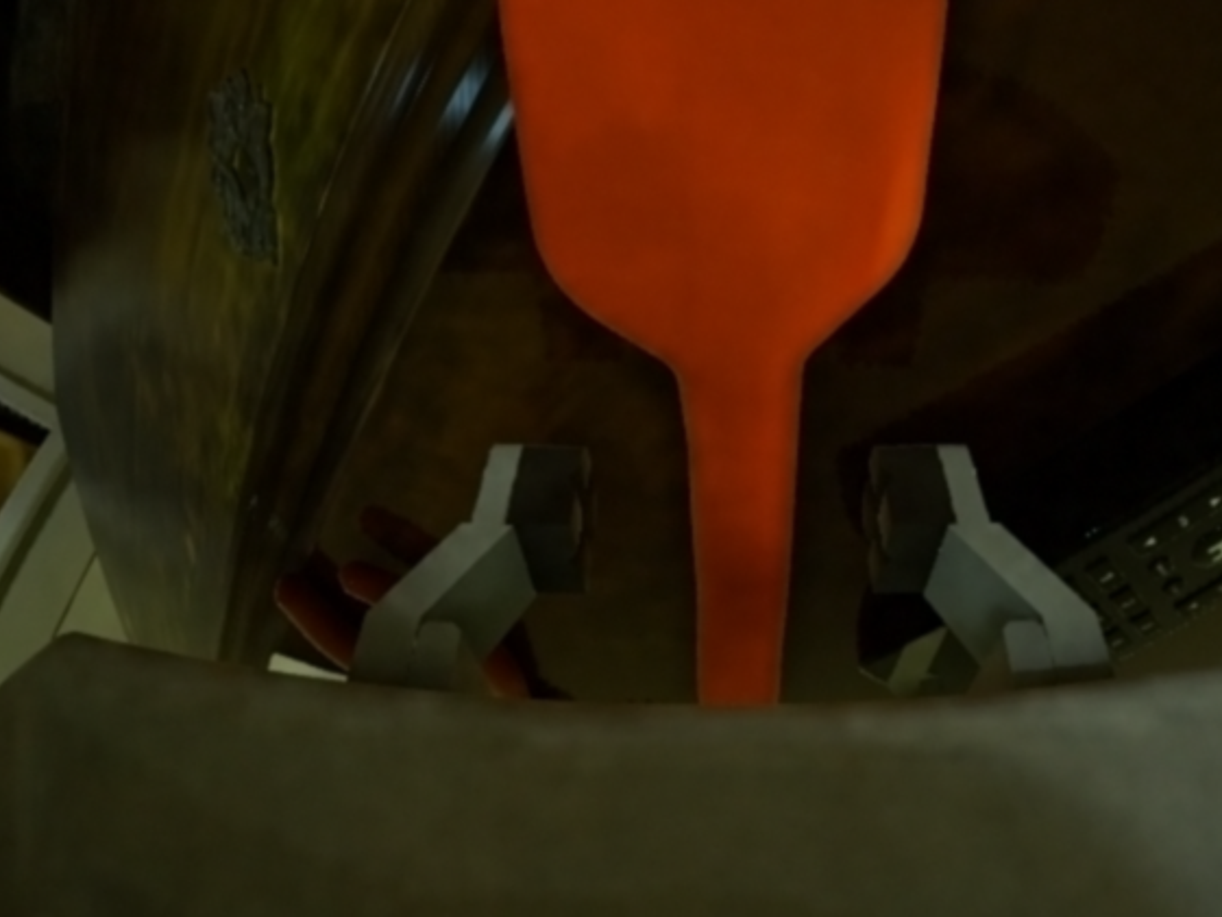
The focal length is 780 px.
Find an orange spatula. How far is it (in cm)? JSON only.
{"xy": [752, 151], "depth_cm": 9.5}
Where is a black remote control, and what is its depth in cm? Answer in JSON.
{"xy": [1214, 449], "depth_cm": 11.4}
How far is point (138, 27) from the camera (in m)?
0.186
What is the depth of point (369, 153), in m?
0.108
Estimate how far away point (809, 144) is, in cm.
9.4
